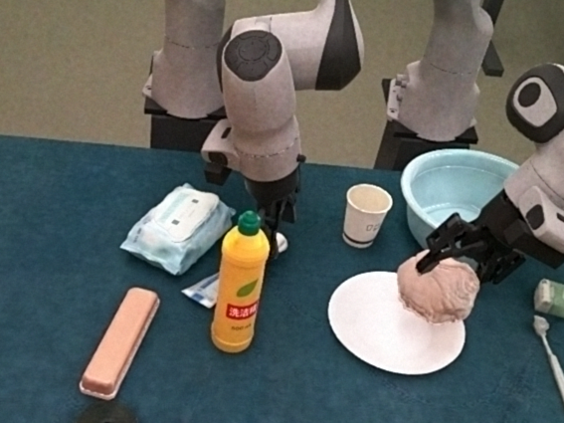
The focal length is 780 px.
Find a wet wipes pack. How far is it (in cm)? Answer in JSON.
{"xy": [179, 228], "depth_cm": 121.9}
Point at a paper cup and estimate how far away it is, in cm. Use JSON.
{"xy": [367, 198], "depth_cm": 132.4}
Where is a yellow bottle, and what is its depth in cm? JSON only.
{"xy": [244, 290], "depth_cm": 104.6}
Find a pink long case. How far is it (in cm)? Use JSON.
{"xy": [136, 304], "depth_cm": 116.3}
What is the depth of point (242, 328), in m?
1.106
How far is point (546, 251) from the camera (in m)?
0.994
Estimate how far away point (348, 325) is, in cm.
118.9
